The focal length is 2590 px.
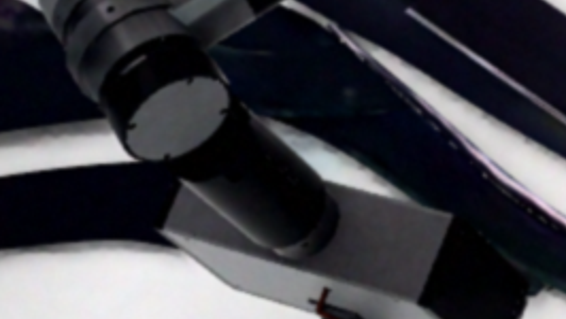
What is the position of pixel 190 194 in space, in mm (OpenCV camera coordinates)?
(-43, 16, 1213)

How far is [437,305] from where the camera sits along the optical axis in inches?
44.88

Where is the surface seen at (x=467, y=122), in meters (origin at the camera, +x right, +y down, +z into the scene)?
(0.109, -0.022, 1.545)

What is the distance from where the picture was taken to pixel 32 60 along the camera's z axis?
1577mm

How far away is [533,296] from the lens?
57.34 inches

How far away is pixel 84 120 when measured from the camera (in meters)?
1.543

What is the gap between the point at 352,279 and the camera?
3.794 ft

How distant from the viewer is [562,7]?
160.5 cm

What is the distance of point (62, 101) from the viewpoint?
1.554 m

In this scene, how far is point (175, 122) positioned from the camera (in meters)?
1.069

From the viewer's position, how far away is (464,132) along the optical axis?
153.9 centimetres
